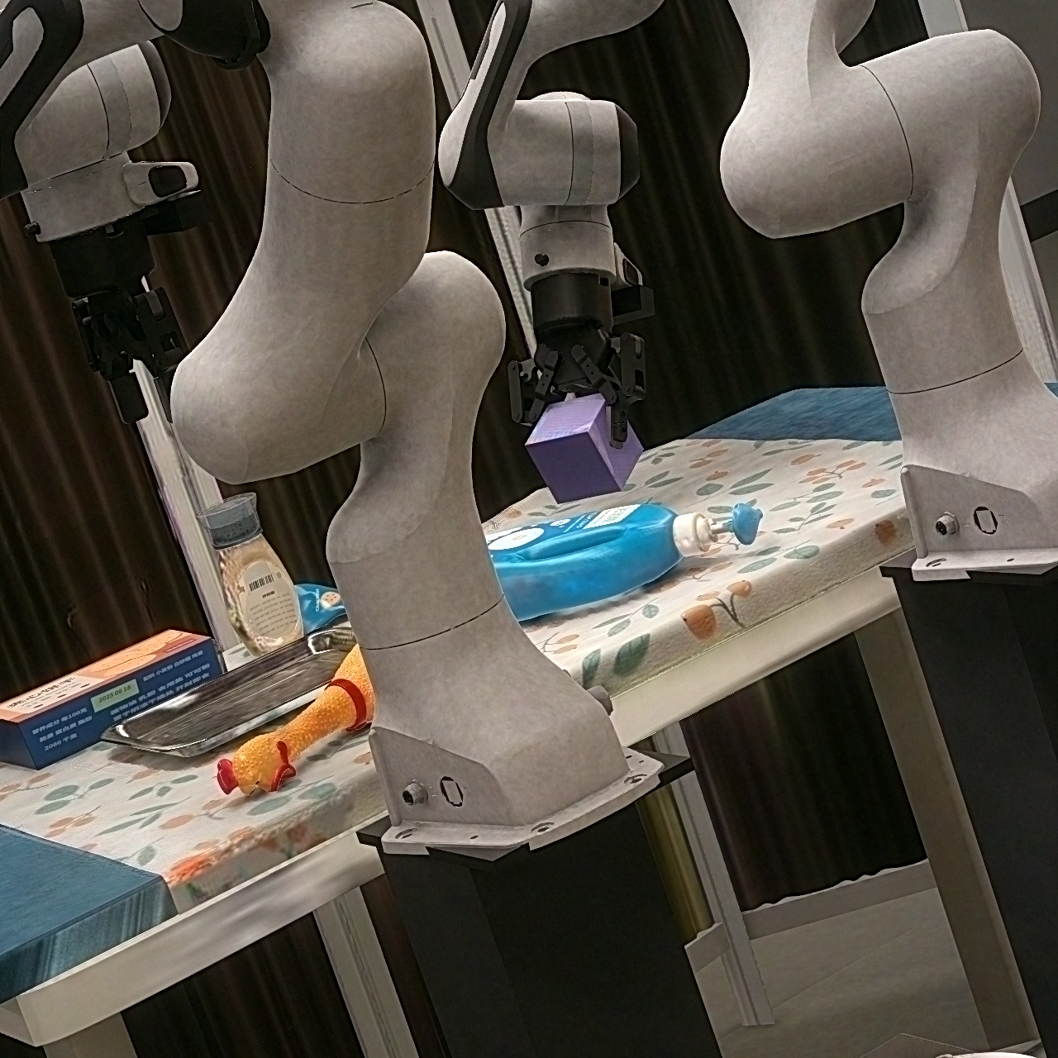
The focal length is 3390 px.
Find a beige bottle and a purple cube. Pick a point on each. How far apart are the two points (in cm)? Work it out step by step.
Beige bottle: pixel (278, 624), depth ≈ 310.2 cm
Purple cube: pixel (574, 447), depth ≈ 311.1 cm
Difference across the image ≈ 31.6 cm
Depth difference = 311.1 − 310.2 = 0.9 cm
Total distance = √(difference across the image² + depth difference²) = √(31.6² + 0.9²) = 31.6 cm
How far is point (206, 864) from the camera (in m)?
2.555
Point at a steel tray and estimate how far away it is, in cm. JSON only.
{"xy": [312, 670], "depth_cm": 300.3}
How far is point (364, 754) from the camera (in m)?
2.677
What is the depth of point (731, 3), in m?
2.650
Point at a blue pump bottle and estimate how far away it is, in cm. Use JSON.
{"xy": [541, 558], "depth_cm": 291.7}
